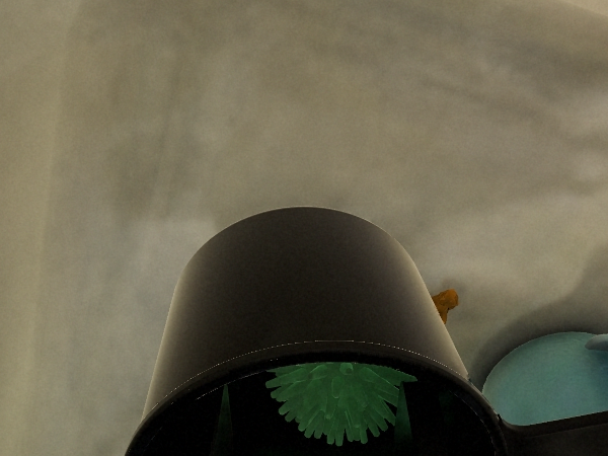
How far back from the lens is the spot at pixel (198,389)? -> 10.0cm
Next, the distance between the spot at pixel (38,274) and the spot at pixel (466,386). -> 13.1cm
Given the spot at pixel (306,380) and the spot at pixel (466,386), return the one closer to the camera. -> The spot at pixel (466,386)
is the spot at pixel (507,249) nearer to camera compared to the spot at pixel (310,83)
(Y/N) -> N
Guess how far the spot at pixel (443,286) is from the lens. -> 23.6cm
